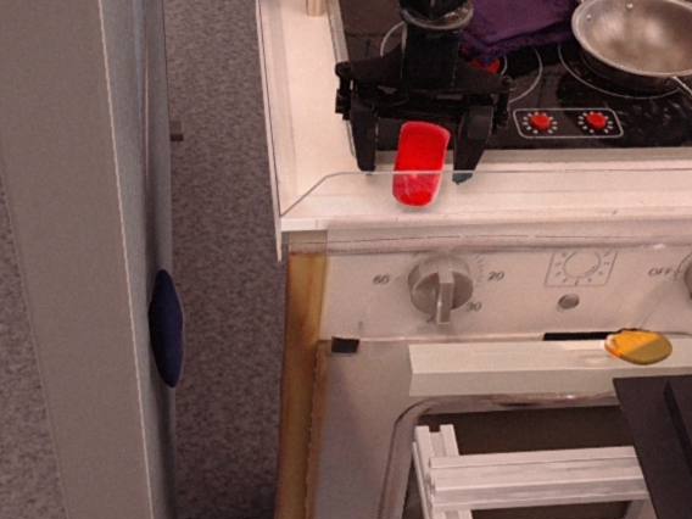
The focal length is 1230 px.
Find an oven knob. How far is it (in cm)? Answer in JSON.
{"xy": [442, 295], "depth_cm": 74.9}
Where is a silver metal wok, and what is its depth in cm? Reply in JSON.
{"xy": [635, 42], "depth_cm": 84.5}
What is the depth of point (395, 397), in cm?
85.0
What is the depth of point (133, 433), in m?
0.604
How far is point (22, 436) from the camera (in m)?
1.373
